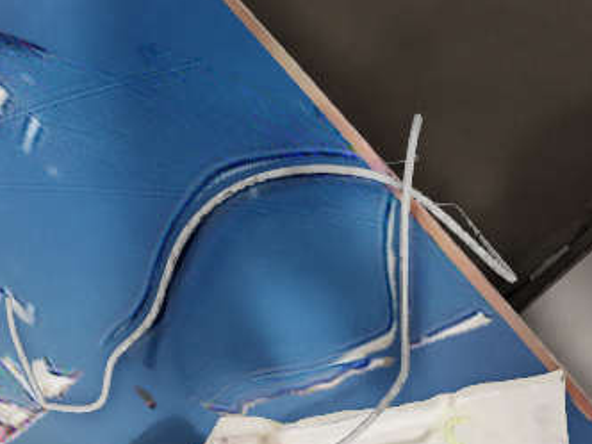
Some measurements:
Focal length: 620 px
Prompt: How far back from the lens is the white charging cable located at [403, 284]?
Response: 270 mm.

Prompt: Which has the lower depth value, the spot at [341, 157] or the spot at [321, 50]?
Response: The spot at [341, 157].

Prompt: Give an estimate of the distance between the white charging cable located at [403, 284] and the spot at [321, 50].
Response: 816 mm.

Prompt: Can you tell how far the spot at [166, 443] is from the camera?
Response: 313 mm.

Prompt: So how far away from us is the spot at [407, 312] in this picture?
Response: 271 mm.

Prompt: In this picture, how far from the camera is the spot at [166, 65]?
Response: 299 mm.

Prompt: depth of the spot at [222, 234]
Response: 297 mm.

Prompt: How far into the scene is the spot at [195, 311], counting from the camera?
Response: 303 mm.

